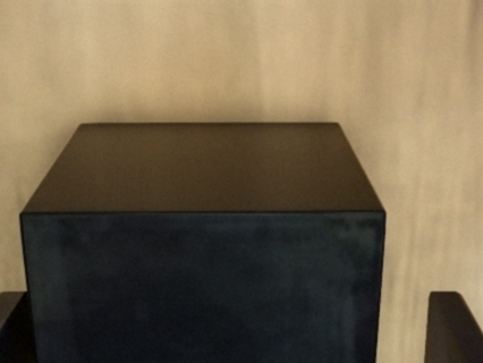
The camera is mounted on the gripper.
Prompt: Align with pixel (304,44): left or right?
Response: right

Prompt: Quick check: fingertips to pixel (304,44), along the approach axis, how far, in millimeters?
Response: 35 mm

